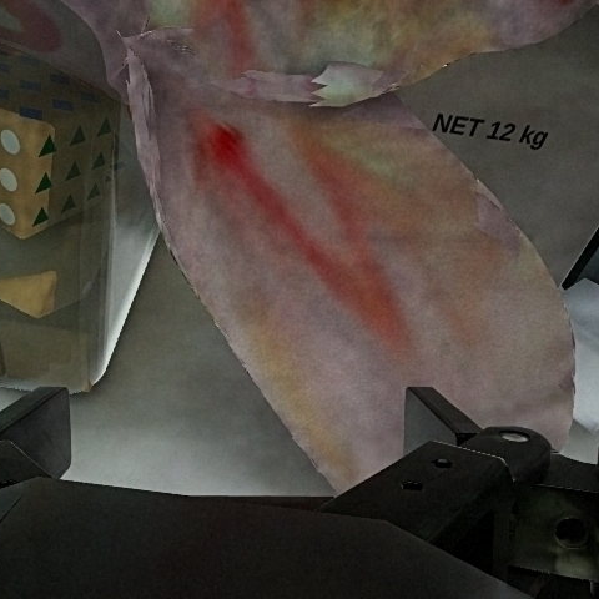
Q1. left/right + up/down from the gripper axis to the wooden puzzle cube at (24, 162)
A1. left: 89 millimetres / up: 79 millimetres

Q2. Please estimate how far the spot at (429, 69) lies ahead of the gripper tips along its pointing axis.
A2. 28 millimetres

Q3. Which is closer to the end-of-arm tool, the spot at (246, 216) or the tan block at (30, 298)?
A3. the spot at (246, 216)

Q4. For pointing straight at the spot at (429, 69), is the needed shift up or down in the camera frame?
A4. up

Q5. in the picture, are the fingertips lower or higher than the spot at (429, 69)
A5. lower

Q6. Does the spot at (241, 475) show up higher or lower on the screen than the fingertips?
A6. lower

